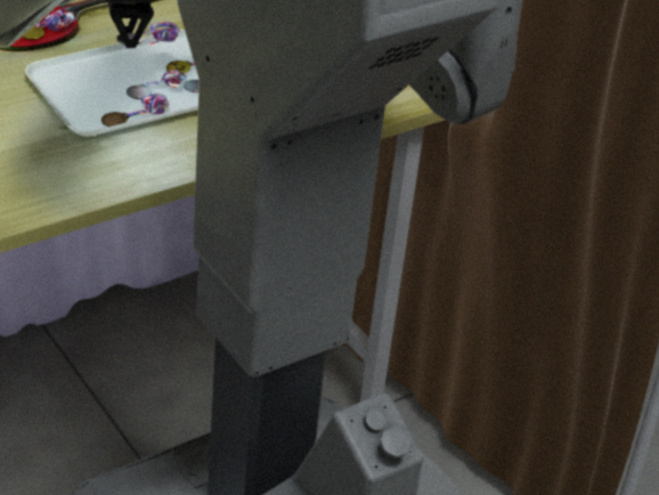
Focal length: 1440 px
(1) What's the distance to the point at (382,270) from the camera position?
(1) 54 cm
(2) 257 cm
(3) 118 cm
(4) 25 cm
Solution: 2
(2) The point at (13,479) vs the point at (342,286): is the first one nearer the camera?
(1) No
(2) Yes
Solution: 1
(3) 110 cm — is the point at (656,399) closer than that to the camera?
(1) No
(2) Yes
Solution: 1
